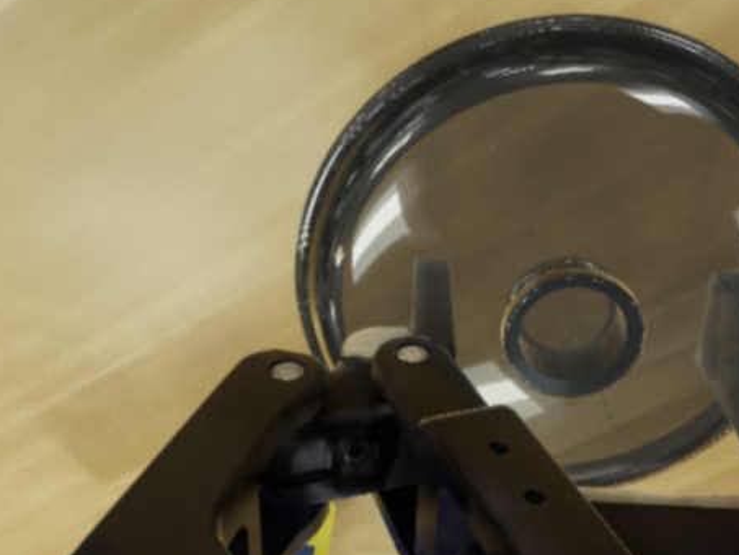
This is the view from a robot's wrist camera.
What distance separates the spot at (302, 498) from the camera? Use a full sentence.
Answer:
From the lens, the spot at (302, 498) is about 123 mm away.
Give me the range from the camera to the spot at (454, 461). Use a full sentence.
Answer:
The spot at (454, 461) appears at a camera distance of 93 mm.
More than 90 mm between the camera and the spot at (173, 245)?
Answer:
yes
The spot at (35, 338) — depth? Use a full sentence.
Answer:
The spot at (35, 338) appears at a camera distance of 206 mm.
How far apart are the spot at (17, 26) and the spot at (302, 498) in real space, point to point? Use a full sentence.
Answer:
The distance from the spot at (17, 26) to the spot at (302, 498) is 119 mm.
How far away from the viewer does the spot at (198, 100) sit? Use a full sentence.
Answer:
The distance between the lens and the spot at (198, 100) is 177 mm.
